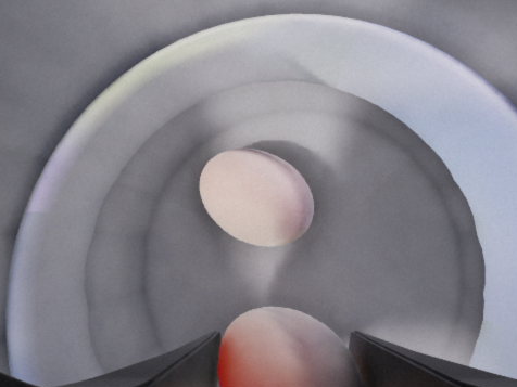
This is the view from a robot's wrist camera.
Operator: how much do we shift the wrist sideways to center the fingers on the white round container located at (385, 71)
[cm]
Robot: I'd say 4.3 cm right.
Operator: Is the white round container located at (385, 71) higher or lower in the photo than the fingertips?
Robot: The white round container located at (385, 71) is higher in the photo.
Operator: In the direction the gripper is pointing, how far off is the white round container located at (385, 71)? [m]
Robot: I'd say 0.056 m.
